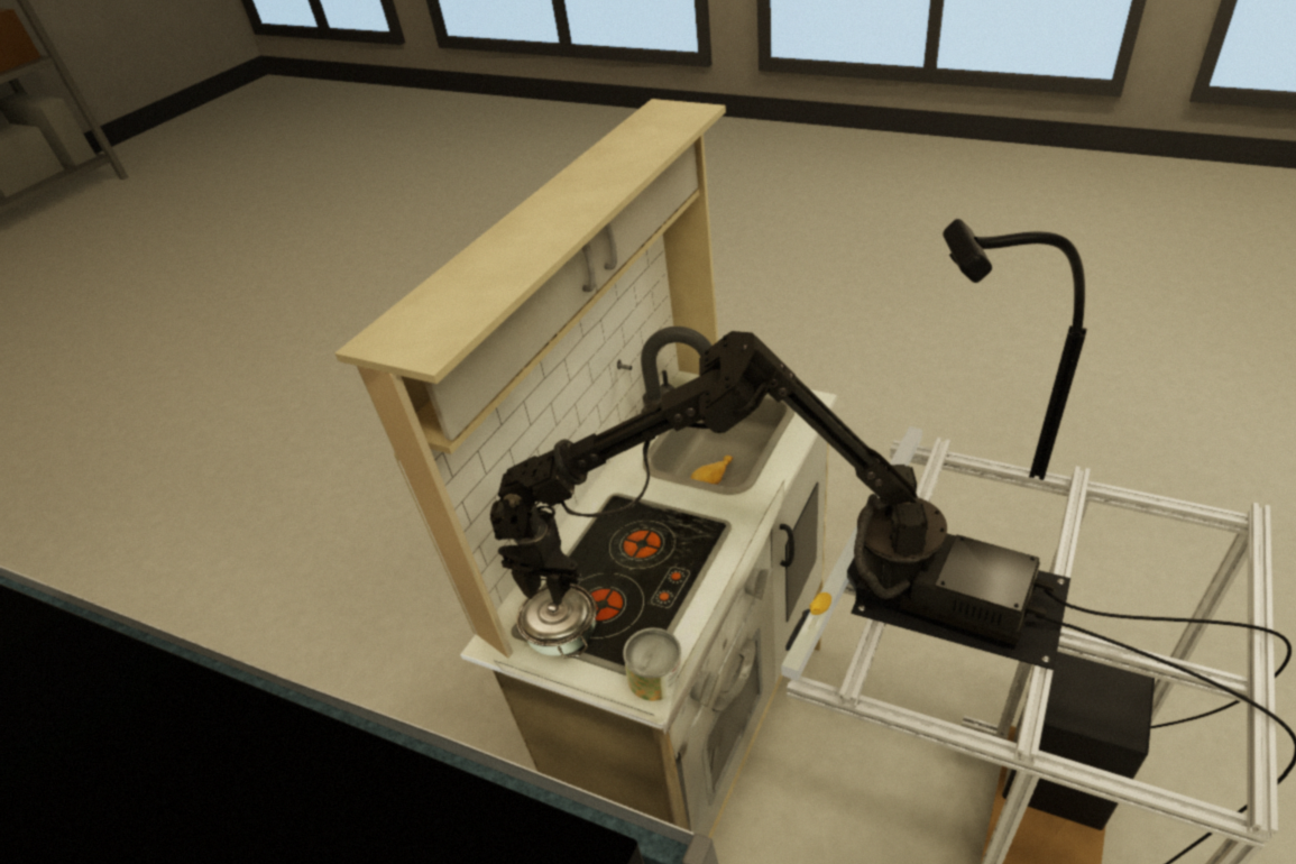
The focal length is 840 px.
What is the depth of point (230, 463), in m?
2.440
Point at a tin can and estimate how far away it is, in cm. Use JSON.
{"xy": [646, 662], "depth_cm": 96.4}
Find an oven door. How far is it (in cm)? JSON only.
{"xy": [753, 678], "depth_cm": 133.9}
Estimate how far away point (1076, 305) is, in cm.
97.4
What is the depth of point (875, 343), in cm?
265.5
